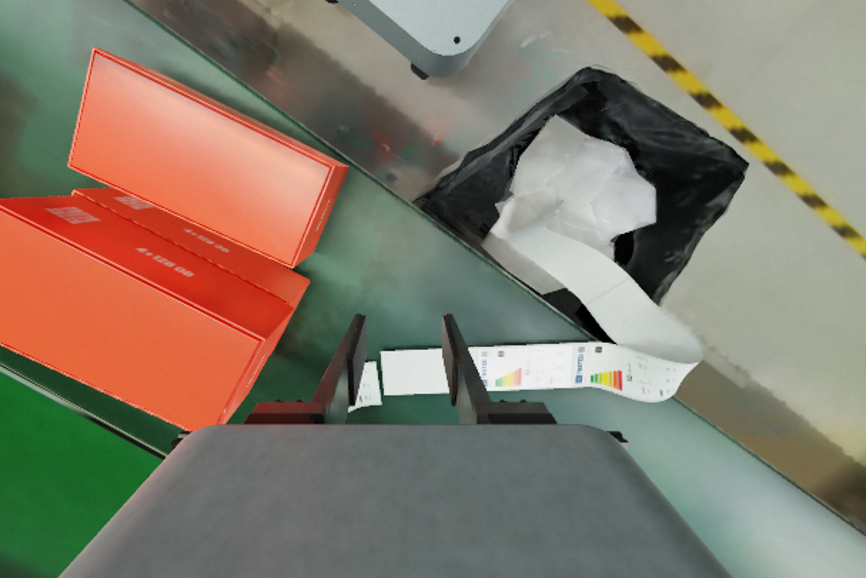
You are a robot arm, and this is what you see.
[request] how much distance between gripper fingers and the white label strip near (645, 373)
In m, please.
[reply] The gap is 0.247 m.
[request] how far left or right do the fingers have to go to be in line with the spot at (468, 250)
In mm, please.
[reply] Best guess: 61 mm right.
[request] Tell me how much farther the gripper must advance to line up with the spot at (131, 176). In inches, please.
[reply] 2.0 in more.
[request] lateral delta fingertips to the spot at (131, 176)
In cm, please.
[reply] I'd say 20.5 cm left.
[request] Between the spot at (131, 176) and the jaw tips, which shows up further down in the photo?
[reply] In the photo, the jaw tips appear further down.
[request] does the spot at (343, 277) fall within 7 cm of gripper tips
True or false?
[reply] False.
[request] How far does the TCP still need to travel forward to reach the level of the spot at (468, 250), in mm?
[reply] Around 104 mm forward.
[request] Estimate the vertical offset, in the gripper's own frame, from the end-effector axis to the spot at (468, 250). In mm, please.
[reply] It's 34 mm up in the gripper's frame.
